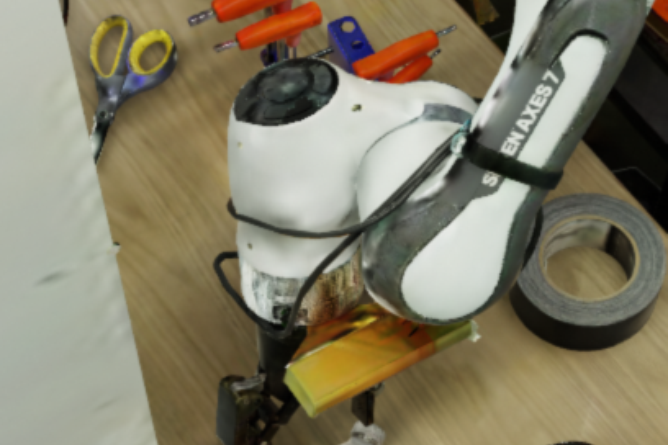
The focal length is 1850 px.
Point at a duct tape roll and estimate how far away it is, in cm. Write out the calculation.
Location: (595, 316)
Endpoints: (562, 348), (621, 199)
Size in pixels = sqrt((621 - 562)^2 + (348 - 199)^2) = 160 px
Physical size ≈ 13.6 cm
Depth = focal length * physical size / size in pixels = 1850 * 13.6 / 160 = 157.2 cm
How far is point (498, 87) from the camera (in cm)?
110.3
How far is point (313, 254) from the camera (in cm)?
125.8
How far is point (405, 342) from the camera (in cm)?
128.3
